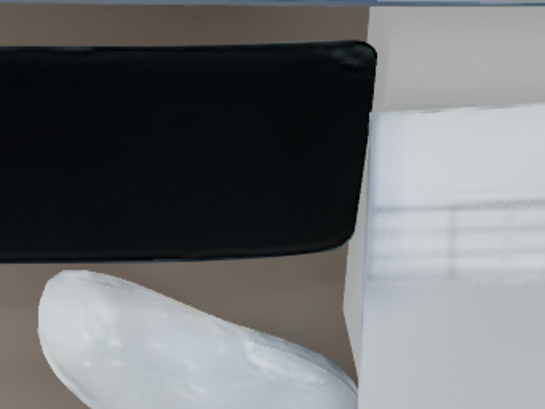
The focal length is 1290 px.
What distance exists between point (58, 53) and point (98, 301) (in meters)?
0.053

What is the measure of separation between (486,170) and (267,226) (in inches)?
1.62

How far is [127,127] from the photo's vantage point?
19.1cm

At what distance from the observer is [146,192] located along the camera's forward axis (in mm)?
196

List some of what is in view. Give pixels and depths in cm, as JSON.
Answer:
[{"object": "long black case", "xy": [195, 130], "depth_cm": 19.3}]

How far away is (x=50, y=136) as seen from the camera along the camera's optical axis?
0.190 meters

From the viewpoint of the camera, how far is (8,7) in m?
0.201

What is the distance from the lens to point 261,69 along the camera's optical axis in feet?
0.629

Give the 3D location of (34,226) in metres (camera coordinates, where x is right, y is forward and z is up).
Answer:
(-0.037, 0.196, -0.003)

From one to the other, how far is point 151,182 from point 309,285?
0.149 ft

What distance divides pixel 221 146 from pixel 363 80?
24 millimetres

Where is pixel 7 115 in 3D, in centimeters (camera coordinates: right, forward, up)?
(-3.9, 18.7, 1.3)

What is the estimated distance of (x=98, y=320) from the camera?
0.722 ft

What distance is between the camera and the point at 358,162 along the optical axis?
0.671 feet

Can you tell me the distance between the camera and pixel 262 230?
0.670 ft
